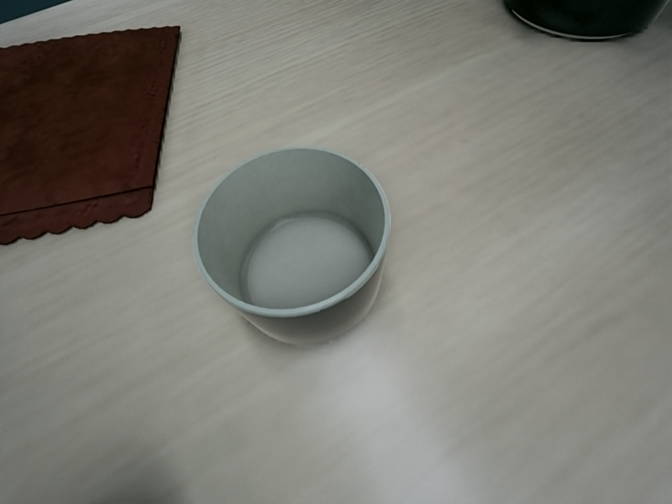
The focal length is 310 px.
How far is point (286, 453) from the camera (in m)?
0.099
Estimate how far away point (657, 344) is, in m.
0.108
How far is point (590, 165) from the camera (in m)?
0.145
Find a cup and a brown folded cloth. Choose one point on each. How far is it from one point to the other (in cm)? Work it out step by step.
Cup: at (270, 264), depth: about 12.5 cm
Brown folded cloth: at (17, 229), depth: about 14.4 cm
Offset in the image plane: about 12.2 cm
Depth offset = 14.4 - 12.5 = 1.9 cm
Total distance = sqrt(offset in the image plane^2 + depth offset^2) = sqrt(12.2^2 + 1.9^2) = 12.3 cm
